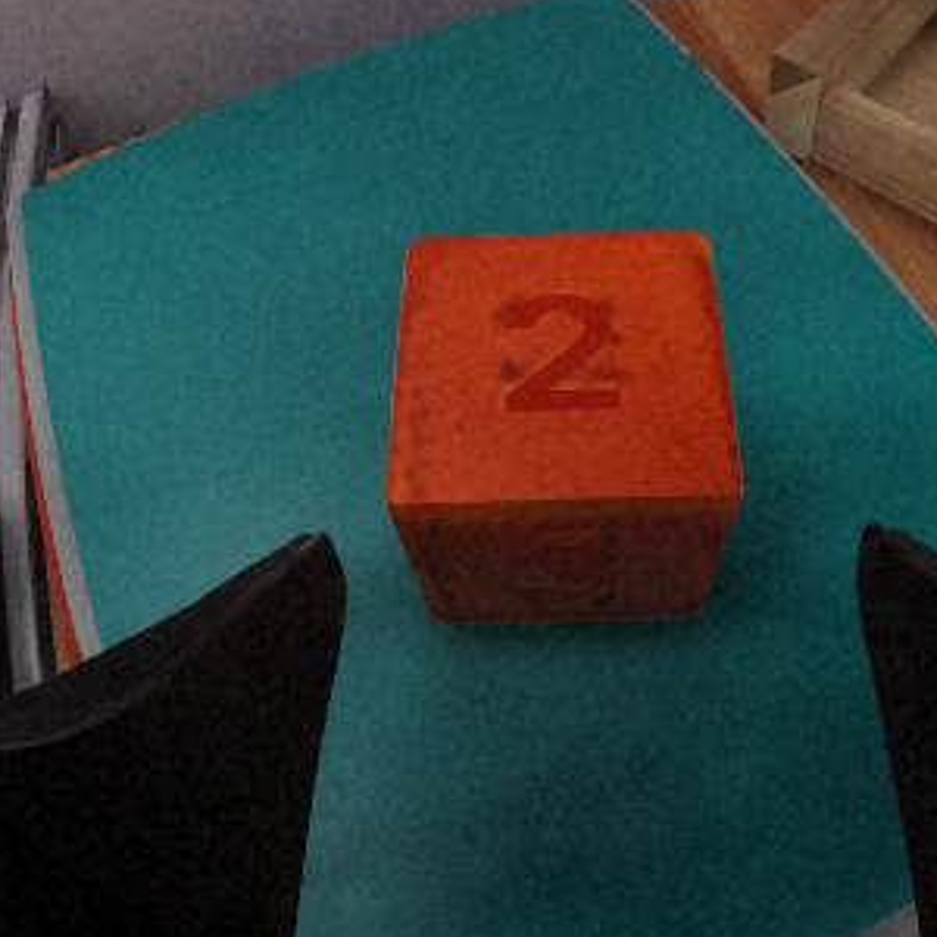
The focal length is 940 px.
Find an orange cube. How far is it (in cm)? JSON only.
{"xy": [510, 507], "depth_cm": 15.7}
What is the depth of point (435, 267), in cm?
17.7
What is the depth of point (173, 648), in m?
0.098
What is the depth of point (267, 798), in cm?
11.5
